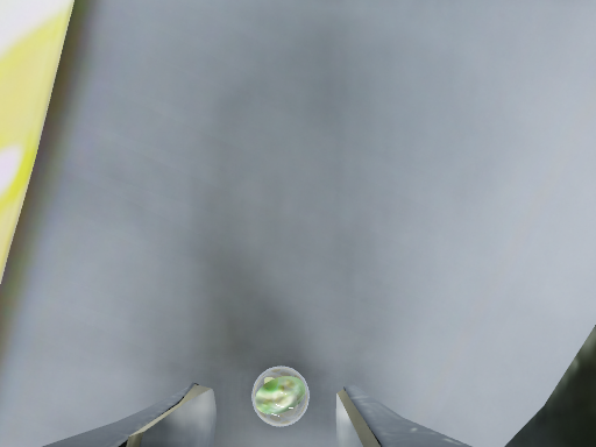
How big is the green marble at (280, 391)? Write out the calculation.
Physical size: about 1.4 cm
Edges: (280, 366), (280, 425)
Size in the image = 425 - 366 = 59 px
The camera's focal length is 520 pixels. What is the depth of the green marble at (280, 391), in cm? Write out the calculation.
Depth = focal length * physical size / size in the image = 520 * 1.4 / 59 = 12.3 cm
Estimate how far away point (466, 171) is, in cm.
12.1
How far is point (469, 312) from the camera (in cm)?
13.1
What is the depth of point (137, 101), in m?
0.118
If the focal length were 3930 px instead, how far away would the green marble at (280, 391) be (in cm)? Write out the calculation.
Depth = focal length * physical size / size in the image = 3930 * 1.4 / 59 = 93.3 cm
